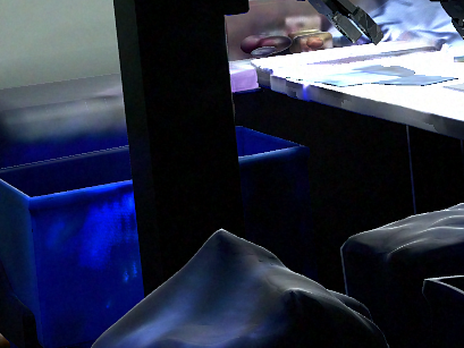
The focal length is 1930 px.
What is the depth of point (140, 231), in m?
3.530
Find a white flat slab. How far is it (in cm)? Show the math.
Pixel: (351, 57)
Opposite edges: (256, 68), (426, 44)
Apparent size = √((426 - 256)² + (68 - 44)²) = 172 px
Real size ≈ 38.8 cm
Distance from the camera = focal length × real size / apparent size = 1930 × 38.8 / 172 = 435.4 cm
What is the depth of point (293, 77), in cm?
398.2
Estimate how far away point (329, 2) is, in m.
3.768
